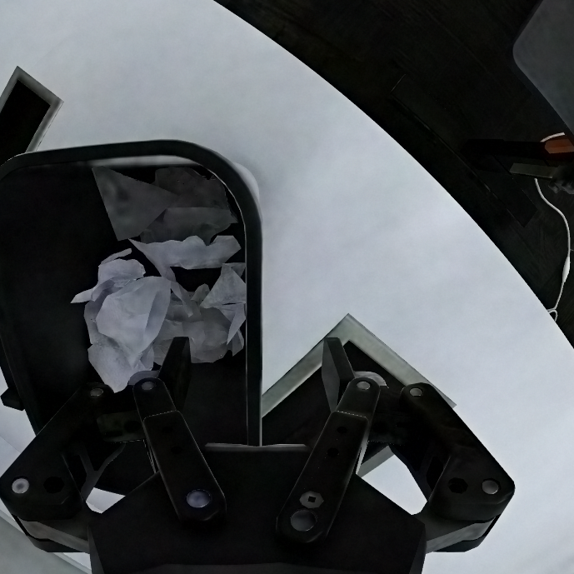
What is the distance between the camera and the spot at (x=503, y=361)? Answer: It's roughly 33.8 centimeters from the lens.
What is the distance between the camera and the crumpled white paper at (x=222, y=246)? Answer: It's roughly 22.1 centimeters from the lens.
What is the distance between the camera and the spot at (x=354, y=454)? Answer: It's roughly 9.3 centimeters from the lens.
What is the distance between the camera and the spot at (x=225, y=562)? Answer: It's roughly 6.7 centimeters from the lens.
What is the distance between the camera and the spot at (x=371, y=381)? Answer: It's roughly 13.3 centimeters from the lens.
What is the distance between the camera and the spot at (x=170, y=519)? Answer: It's roughly 7.6 centimeters from the lens.
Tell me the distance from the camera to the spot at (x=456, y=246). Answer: Roughly 29.7 centimeters from the viewpoint.
